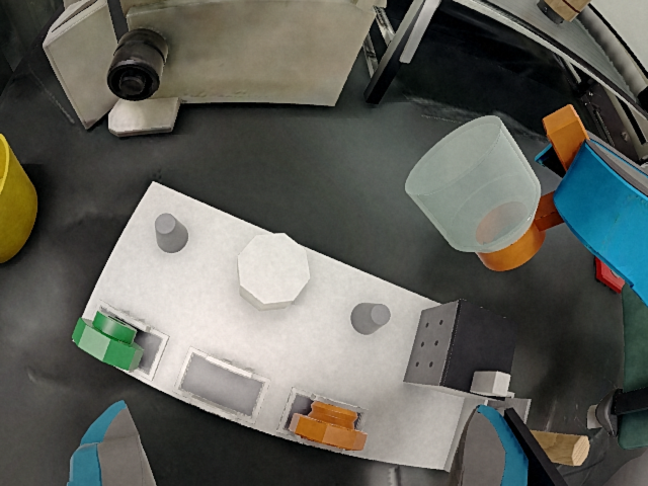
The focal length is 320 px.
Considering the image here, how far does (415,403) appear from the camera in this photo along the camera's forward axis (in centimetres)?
21.4

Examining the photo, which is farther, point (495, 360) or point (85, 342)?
point (495, 360)

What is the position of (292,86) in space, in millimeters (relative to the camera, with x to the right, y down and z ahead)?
(-28, -139, 261)

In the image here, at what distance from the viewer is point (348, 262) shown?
0.810ft

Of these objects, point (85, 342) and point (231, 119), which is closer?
point (85, 342)

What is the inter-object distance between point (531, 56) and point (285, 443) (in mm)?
806

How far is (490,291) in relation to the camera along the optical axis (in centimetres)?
27.6

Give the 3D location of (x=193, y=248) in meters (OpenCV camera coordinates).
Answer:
(-0.090, 0.004, 0.210)

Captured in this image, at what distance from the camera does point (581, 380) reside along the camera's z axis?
0.28 meters

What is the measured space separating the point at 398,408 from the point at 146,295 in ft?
0.64

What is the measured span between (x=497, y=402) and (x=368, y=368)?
0.389 feet

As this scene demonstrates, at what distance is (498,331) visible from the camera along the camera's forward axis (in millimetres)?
193

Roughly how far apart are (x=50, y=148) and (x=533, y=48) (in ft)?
2.97

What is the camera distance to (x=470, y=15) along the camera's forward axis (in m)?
0.50

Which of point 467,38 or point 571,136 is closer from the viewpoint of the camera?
point 571,136

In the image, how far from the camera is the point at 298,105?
291mm

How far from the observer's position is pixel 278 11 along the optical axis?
7.12 inches
